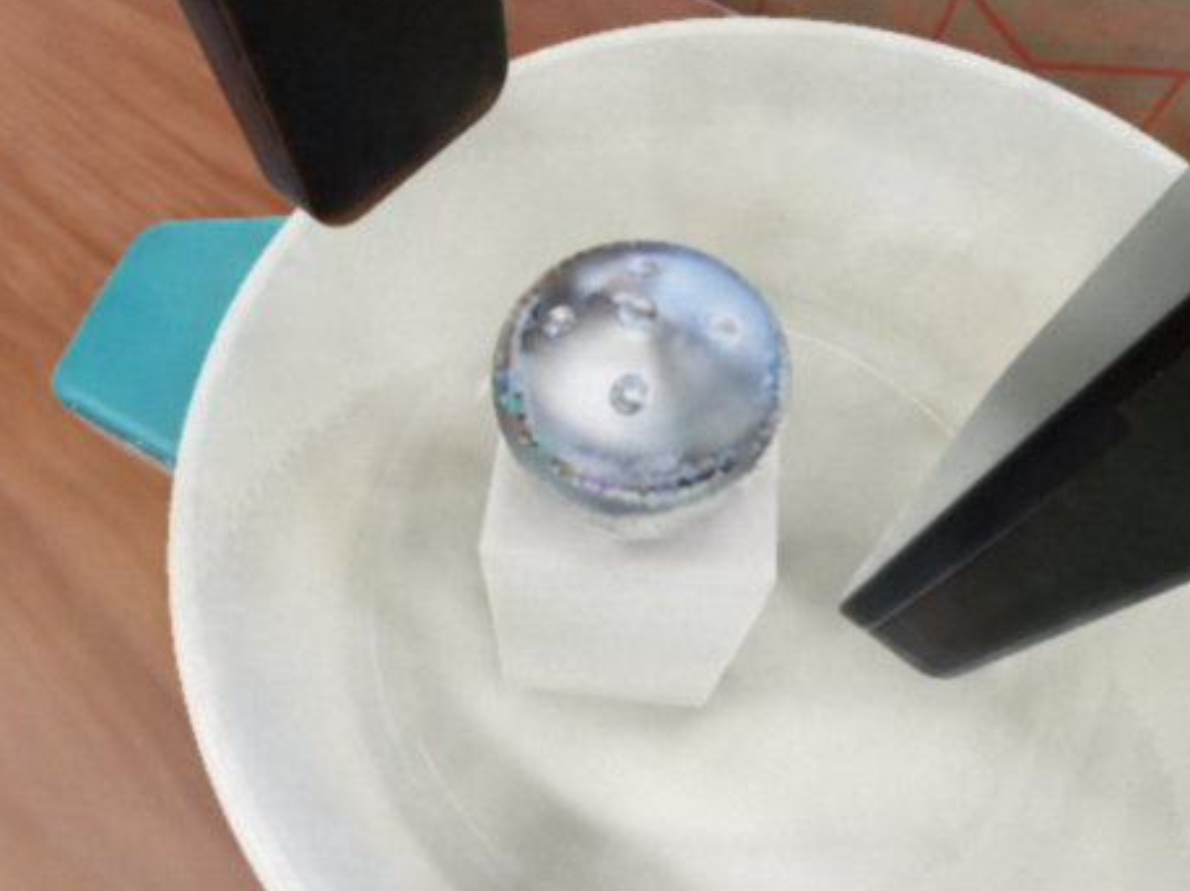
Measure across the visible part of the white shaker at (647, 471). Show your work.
True size ≈ 2.7 cm
Edge pixels: (496, 458), (776, 482)
Size in pixels = √((776 − 496)² + (482 − 458)²) = 281 px
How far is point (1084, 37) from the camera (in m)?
0.19
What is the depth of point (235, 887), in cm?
11.6
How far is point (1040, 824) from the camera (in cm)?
11.0
